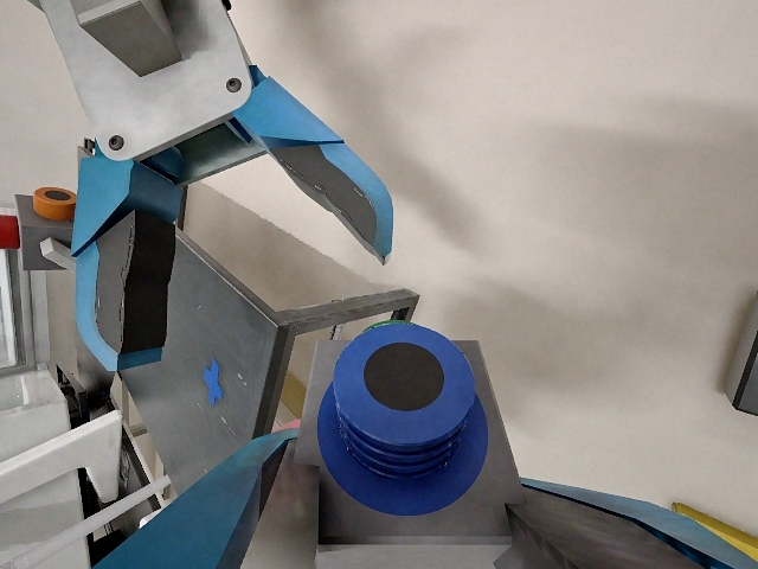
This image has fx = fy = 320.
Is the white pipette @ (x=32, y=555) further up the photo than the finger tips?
No.
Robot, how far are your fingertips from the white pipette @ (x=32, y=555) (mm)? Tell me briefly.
About 389 mm.
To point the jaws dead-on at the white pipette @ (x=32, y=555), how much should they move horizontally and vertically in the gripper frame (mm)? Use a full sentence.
It's 308 mm to the left and 150 mm down in the gripper's frame.
